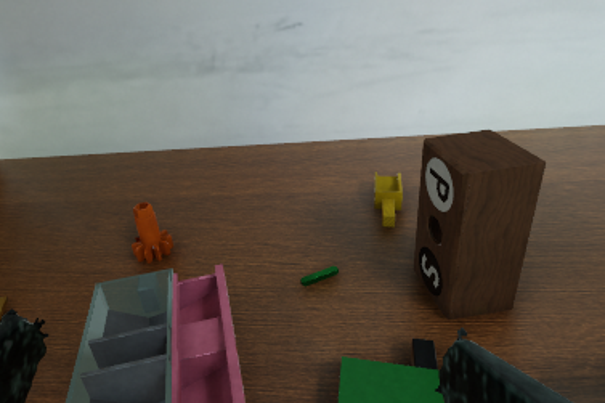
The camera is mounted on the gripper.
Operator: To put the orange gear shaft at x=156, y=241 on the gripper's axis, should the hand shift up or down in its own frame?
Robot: Down
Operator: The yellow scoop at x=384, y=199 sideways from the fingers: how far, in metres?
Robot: Right by 0.135 m
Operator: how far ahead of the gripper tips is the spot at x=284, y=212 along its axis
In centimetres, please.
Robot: Approx. 33.9 cm
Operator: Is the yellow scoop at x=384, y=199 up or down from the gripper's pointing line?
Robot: Down
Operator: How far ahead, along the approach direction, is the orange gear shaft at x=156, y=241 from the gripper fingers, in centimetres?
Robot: Approx. 27.8 cm
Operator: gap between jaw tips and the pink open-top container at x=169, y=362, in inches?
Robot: Approx. 6.6 in
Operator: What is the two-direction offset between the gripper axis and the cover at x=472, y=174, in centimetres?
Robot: Right by 13.3 cm; down by 2.4 cm
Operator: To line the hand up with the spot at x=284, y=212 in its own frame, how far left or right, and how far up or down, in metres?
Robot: Right by 0.030 m; down by 0.144 m
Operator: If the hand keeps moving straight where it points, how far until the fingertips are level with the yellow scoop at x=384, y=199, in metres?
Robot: Approx. 0.323 m
